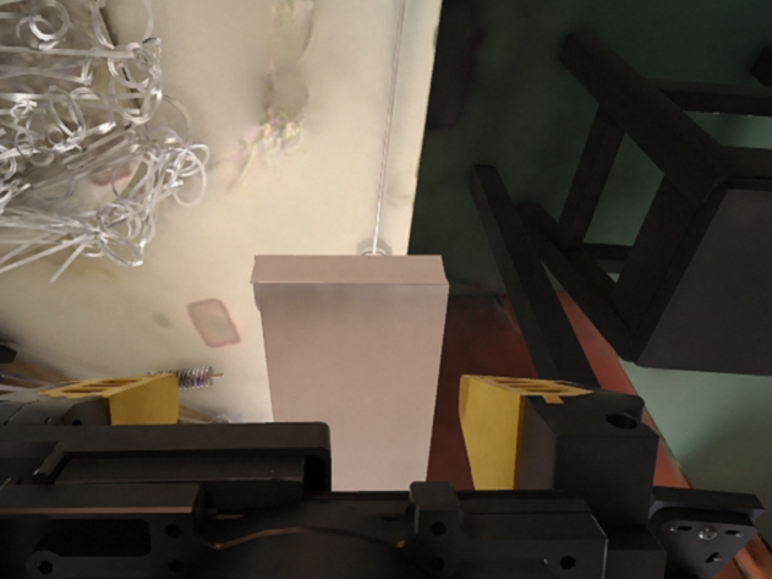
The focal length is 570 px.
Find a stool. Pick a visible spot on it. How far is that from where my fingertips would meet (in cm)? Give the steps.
Where the fingertips would meet: at (318, 397), depth ≈ 18.7 cm
Stool: at (710, 290), depth ≈ 64.6 cm
Forward = object depth − fingertip depth = 64.6 − 18.7 = 45.9 cm
Right of the fingertips ≈ 44.1 cm
Down from the fingertips ≈ 1.0 cm
Straight-line distance = √(forward² + right² + down²) = √(45.9² + 44.1² + 1.0²) = 63.7 cm
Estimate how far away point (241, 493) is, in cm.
9.2
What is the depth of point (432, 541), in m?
0.086
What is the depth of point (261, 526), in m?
0.087
